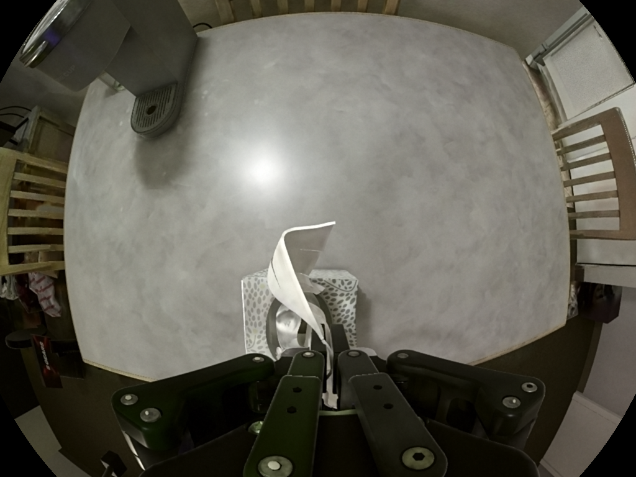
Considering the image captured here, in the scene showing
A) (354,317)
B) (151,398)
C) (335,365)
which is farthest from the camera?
(354,317)

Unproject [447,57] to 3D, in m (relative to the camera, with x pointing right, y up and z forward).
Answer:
(0.276, 0.386, 0.367)

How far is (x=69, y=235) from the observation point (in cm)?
35.5

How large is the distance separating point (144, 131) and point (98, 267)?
0.287 meters

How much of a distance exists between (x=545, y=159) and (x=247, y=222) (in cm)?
64.2

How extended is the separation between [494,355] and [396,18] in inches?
29.34

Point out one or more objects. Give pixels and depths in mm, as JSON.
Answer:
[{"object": "white tissue", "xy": [287, 292], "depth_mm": 135}, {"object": "gray coffee maker", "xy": [159, 45], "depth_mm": 248}, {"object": "chair", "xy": [563, 131], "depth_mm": 494}]

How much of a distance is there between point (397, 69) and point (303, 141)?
24.0 cm

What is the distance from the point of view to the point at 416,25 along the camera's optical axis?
369 mm

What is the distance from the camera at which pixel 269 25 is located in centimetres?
36.7

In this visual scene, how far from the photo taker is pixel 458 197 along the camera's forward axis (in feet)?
1.177

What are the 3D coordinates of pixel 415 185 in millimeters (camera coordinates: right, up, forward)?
(154, 84, 359)

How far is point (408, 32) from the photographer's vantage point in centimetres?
36.8

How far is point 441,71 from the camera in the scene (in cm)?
36.6

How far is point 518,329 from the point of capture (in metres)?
0.353

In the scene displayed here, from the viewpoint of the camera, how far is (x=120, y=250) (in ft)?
1.164

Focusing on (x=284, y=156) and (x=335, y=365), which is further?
(x=284, y=156)

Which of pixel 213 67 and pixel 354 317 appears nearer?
pixel 354 317
